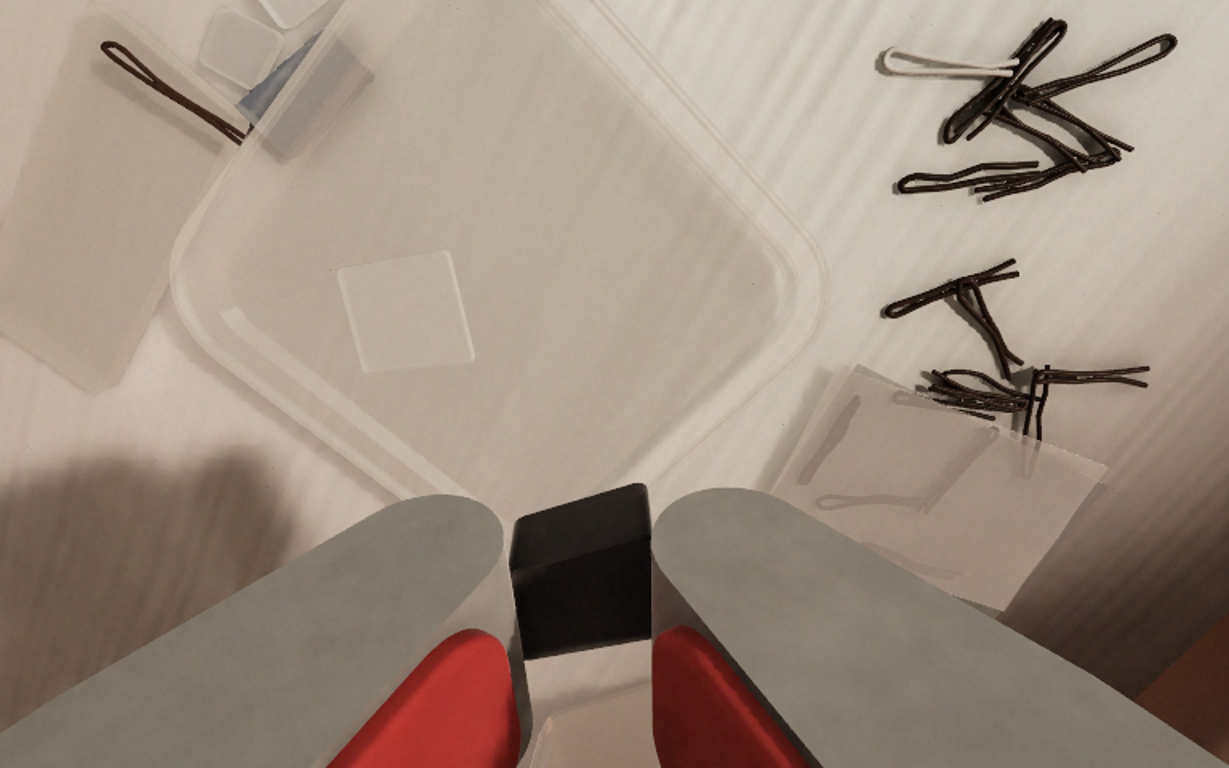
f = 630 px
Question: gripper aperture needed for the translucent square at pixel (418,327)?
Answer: Approximately 34mm.

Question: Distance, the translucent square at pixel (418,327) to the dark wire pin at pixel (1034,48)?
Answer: Just about 179mm.

